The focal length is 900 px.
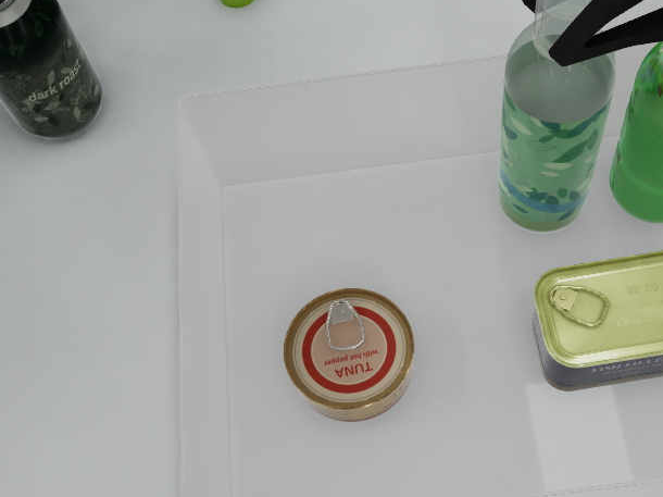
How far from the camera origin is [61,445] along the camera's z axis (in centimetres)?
54.4

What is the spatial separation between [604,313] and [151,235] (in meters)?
0.298

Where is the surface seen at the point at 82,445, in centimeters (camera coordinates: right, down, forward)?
(-14.8, 11.8, 54.2)

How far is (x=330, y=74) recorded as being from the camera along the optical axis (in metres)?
0.656

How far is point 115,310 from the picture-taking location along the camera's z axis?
23.00 inches

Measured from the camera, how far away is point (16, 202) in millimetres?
635

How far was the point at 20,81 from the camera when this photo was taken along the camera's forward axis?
1.951 feet

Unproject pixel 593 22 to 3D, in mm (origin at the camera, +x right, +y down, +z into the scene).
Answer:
(118, -101, 406)

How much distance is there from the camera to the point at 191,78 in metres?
0.669

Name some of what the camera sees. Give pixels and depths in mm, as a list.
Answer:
- green bottle [655,183]: 522 mm
- dark bottle [27,58]: 581 mm

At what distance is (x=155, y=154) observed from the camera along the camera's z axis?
2.099 feet

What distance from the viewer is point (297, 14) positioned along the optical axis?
687 mm
